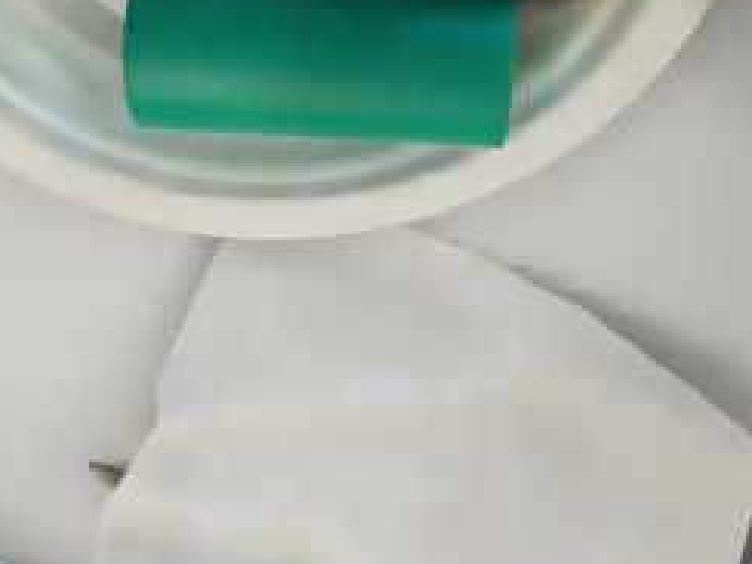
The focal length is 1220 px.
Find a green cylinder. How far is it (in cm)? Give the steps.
Pixel: (405, 23)
Edges: (124, 39), (514, 58)
Apparent span = sqrt((514 - 124)^2 + (58 - 39)^2) = 390 px
Actual span: about 5.9 cm
Depth = focal length * actual span / apparent span = 1220 * 5.9 / 390 = 18.5 cm
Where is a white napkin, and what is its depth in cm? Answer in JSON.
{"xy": [510, 513], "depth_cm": 28.3}
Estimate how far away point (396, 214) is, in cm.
22.1
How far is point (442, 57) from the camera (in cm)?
18.4
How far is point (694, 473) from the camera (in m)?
0.265
